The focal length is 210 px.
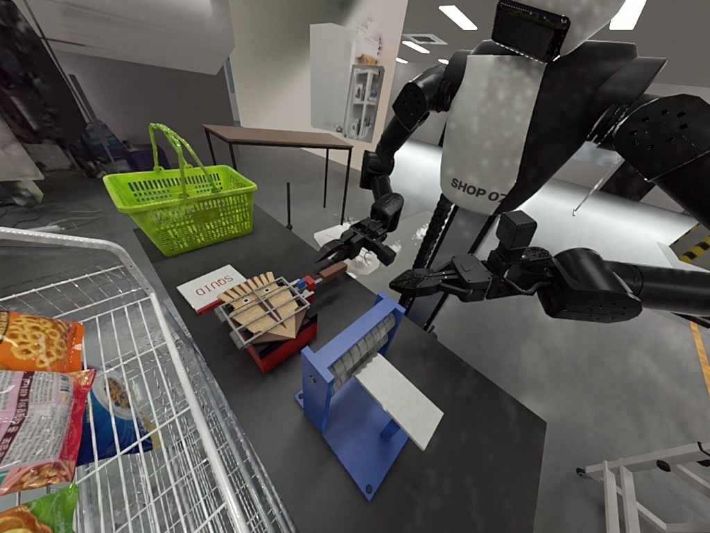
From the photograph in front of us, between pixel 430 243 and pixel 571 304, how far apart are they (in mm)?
593

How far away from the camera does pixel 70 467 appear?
0.991 ft

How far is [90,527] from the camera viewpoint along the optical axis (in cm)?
42.8

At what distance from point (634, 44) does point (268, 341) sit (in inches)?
31.94

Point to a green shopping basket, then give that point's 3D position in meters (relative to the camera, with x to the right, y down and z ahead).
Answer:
[214,214], at (-0.447, -0.164, 0.674)

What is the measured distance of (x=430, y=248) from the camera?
0.962 m

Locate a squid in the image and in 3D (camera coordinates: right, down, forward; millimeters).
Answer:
[291, 331], at (-124, 126, 413)

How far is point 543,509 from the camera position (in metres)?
0.995

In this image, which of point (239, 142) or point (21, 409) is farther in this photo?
point (239, 142)

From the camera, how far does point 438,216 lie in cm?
84.1

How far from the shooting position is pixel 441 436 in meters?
0.399

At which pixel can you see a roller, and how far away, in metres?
[359, 379], 0.306 metres

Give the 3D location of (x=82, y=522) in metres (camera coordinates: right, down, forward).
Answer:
(-1.020, 0.957, 0.794)

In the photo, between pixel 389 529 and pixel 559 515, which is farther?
pixel 559 515

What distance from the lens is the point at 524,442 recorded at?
0.411 metres

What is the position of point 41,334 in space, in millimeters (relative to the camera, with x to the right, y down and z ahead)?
(-551, 120, 373)

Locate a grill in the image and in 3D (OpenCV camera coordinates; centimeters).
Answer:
[339, 266], at (-4.2, 0.1, 56.8)

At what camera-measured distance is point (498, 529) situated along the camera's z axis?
1.048 feet

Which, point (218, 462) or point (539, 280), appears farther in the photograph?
point (539, 280)

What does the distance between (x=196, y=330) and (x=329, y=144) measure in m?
2.022

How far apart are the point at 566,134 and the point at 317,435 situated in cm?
74.5

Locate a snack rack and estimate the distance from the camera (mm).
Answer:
(233,515), 293 mm
